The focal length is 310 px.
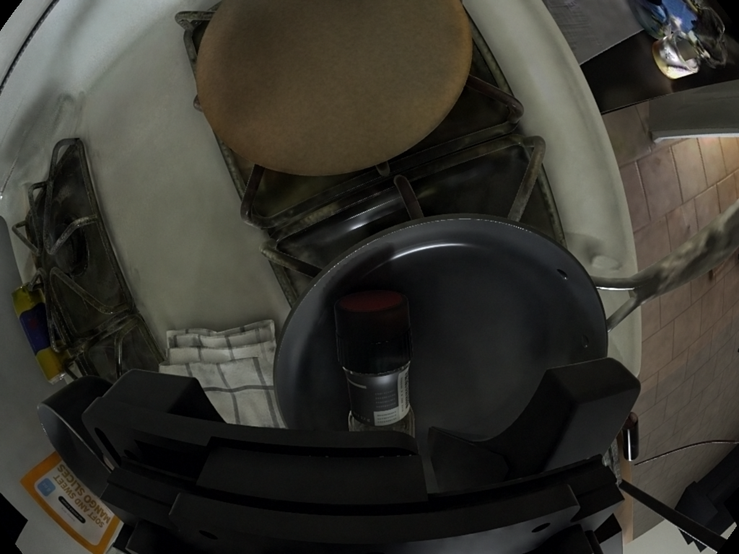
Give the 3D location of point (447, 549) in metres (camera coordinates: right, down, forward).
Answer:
(0.009, 0.030, 0.024)

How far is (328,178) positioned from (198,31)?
0.645 ft

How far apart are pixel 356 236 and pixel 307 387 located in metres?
0.12

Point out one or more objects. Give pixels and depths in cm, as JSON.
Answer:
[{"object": "grate", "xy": [124, 308], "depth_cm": 24.1}]

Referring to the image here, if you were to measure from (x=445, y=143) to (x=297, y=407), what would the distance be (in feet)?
0.67

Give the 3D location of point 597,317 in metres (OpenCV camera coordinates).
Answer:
(0.132, 0.023, 0.143)

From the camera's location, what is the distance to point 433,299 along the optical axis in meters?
0.19

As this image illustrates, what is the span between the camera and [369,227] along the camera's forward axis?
0.759ft

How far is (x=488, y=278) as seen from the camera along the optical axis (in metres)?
0.18

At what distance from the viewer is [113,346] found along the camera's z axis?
0.957ft

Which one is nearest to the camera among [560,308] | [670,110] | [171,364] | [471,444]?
[471,444]

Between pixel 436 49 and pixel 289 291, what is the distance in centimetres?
19.7

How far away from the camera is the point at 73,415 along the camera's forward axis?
0.547ft

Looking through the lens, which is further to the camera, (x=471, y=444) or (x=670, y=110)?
(x=670, y=110)

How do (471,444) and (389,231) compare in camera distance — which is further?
(389,231)

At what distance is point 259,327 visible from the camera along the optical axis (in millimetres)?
237

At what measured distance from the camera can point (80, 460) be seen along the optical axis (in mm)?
214

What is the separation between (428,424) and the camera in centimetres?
21.2
